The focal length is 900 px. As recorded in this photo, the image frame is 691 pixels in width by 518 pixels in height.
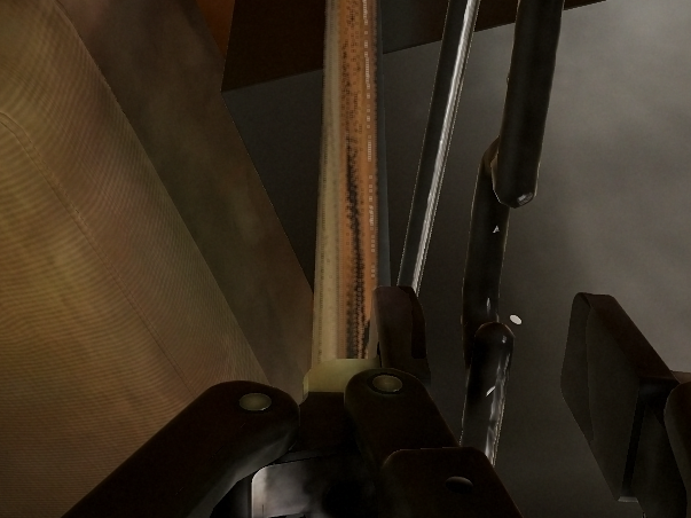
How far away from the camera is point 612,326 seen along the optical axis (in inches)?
6.03

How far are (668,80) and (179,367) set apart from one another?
373 mm

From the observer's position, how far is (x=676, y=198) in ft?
1.683

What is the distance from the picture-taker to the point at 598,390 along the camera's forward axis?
0.155 m

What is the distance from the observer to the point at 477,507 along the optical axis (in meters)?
0.093

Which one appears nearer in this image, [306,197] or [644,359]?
[644,359]

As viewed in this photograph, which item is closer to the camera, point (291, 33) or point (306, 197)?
point (291, 33)

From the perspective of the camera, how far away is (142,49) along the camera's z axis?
73.3 centimetres

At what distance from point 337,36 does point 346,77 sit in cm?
3.0

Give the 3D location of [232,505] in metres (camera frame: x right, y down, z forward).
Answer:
(-0.015, 0.033, 0.119)

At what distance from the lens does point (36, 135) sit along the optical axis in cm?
48.7

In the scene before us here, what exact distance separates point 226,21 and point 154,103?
25.3cm

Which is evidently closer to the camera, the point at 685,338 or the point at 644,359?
the point at 644,359

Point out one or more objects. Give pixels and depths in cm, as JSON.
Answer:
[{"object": "glossy black rod", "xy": [531, 89], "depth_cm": 13.7}, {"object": "clothes rack", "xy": [348, 293], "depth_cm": 27.7}]

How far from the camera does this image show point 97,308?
0.566 m

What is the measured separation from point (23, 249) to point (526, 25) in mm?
445

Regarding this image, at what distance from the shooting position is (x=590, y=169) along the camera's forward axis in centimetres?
49.6

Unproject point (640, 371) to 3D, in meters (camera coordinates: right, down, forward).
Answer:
(0.045, 0.017, 0.137)
